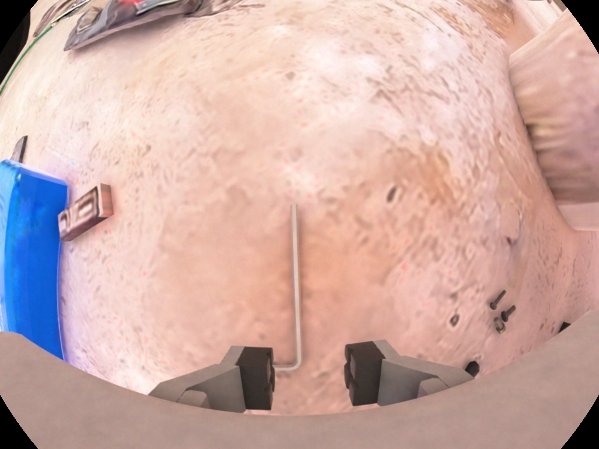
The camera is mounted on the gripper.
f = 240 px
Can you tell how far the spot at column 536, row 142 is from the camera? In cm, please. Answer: 13.6 cm
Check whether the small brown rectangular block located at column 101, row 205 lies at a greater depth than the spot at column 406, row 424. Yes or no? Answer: yes
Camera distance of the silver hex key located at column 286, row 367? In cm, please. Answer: 12.5 cm
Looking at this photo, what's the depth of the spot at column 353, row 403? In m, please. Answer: 0.059 m
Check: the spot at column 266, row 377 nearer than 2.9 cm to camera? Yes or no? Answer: no
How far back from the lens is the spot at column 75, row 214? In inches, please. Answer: 5.1 in
